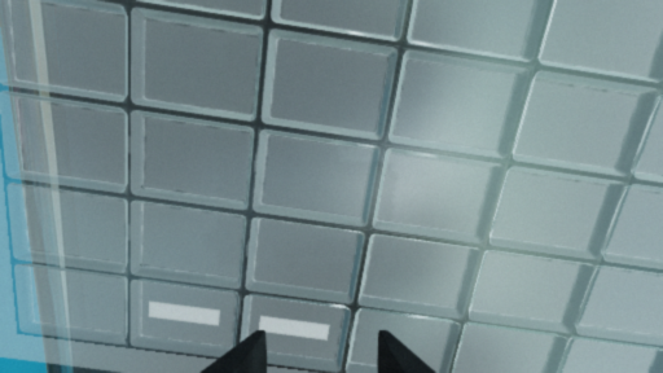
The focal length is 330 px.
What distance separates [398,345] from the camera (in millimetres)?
88

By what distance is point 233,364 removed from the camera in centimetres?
7.5

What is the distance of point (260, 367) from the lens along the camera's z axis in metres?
0.097

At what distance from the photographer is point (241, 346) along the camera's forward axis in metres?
0.087

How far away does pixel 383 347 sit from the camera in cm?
9.2

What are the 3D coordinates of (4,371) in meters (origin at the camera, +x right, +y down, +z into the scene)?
(-1.040, 0.587, 1.046)

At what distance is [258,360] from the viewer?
9.3 cm

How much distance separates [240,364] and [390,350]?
0.037m

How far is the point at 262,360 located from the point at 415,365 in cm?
4.8

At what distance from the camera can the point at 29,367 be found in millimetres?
1042

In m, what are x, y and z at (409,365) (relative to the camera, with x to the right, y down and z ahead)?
(0.018, 0.040, 0.074)

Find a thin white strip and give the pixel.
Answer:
(197,312)

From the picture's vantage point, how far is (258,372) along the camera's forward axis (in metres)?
0.093
